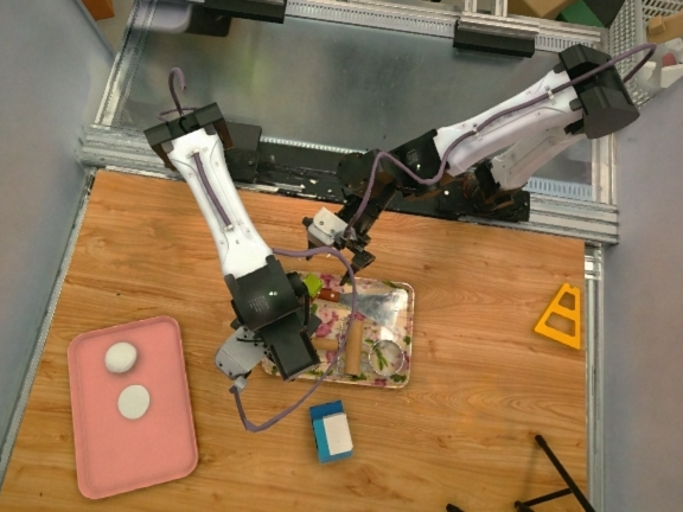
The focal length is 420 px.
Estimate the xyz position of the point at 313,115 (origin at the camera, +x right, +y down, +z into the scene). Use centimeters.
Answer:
(-6.7, -33.4, 99.4)

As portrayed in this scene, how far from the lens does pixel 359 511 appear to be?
79.5cm

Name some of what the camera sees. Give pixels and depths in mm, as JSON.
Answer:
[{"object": "white disc", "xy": [138, 403], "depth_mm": 813}, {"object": "pink tray", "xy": [140, 450], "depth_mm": 797}, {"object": "scraper", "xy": [369, 305], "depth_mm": 881}]

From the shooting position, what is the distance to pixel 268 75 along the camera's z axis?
1.014 m

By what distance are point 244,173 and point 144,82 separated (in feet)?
1.166

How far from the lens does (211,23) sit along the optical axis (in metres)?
1.041

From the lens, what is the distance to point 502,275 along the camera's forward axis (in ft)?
3.022

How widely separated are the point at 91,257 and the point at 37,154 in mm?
225

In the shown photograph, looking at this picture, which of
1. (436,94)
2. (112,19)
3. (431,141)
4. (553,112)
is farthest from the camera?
(112,19)

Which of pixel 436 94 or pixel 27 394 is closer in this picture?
pixel 27 394

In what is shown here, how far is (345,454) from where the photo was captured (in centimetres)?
78.8

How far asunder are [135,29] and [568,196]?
3.655 ft

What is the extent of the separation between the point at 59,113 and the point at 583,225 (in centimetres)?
115.8

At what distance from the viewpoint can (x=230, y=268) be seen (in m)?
0.481

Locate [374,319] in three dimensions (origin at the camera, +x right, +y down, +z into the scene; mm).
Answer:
(67, 132, 875)

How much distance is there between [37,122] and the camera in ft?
2.632

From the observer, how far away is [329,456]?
0.786 meters
